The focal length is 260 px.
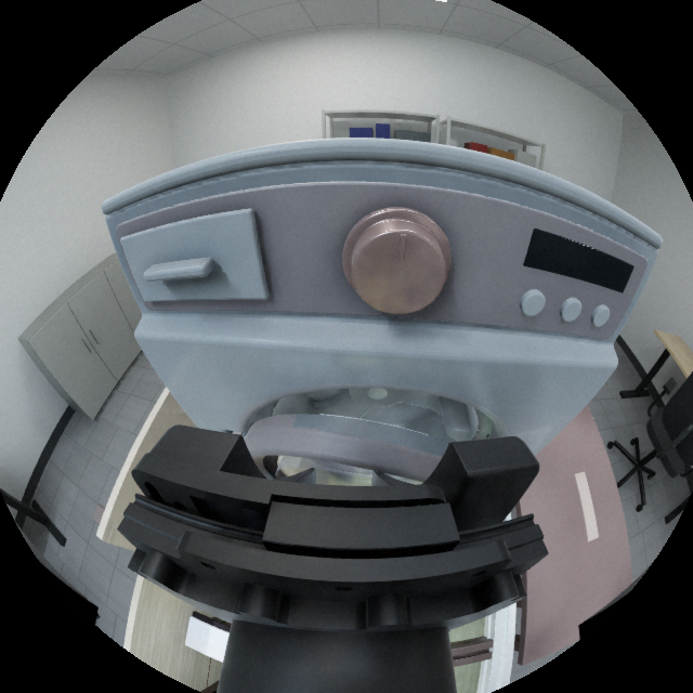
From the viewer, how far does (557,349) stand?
0.127 metres

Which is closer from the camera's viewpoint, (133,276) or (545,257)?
(545,257)

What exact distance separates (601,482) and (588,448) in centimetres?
12.6

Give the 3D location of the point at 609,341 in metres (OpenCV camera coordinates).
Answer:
(0.200, -0.004, 0.124)

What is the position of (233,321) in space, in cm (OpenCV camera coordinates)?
(-7.0, -1.6, 14.8)

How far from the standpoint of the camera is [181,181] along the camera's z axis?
9.2 cm

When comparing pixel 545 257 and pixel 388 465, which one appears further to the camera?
pixel 388 465

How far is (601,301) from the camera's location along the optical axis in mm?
104

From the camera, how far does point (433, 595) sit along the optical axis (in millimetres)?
28

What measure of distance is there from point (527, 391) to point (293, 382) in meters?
0.156

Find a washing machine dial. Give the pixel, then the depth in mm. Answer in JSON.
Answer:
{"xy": [399, 271], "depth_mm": 98}

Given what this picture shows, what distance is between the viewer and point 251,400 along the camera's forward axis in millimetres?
180

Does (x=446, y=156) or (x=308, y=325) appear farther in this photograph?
(x=308, y=325)

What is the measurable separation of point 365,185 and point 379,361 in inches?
3.44

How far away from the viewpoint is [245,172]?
0.305 ft

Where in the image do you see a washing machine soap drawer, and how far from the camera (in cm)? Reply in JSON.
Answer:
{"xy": [185, 263], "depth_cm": 11.2}

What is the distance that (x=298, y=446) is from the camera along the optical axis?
5.92 inches

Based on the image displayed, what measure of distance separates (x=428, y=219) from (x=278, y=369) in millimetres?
115

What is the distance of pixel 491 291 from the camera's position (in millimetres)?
117
